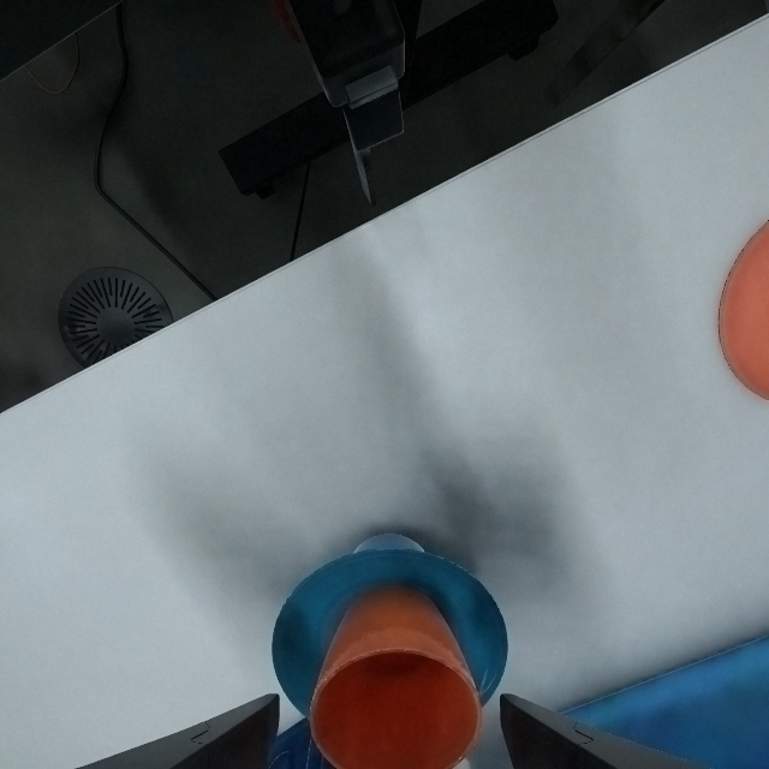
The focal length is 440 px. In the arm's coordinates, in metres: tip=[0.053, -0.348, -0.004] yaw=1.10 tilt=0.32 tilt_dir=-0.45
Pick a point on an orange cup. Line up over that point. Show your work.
Orange cup: pixel (381, 696)
Spot straight below the gripper: (388, 622)
Gap right in the picture: about -0.003 m
Gap up in the picture: about -0.027 m
Picture right, in the arm's axes = (cos(yaw), sin(yaw)) = (cos(1.10), sin(1.10)) = (0.454, 0.891)
Picture up, in the arm's axes = (-sin(yaw), cos(yaw)) = (-0.891, 0.454)
Move = gap right * picture right + gap up * picture up = -0.003 * (0.454, 0.891) + (-0.027) * (-0.891, 0.454) = (0.023, -0.015) m
Goal = tip + move = (0.053, -0.348) + (0.023, -0.015) = (0.076, -0.363) m
Length of the move = sqrt(0.023^2 + (-0.015)^2) = 0.027 m
Lined up before moving (within 0.02 m)? 0.027 >= 0.02, so no
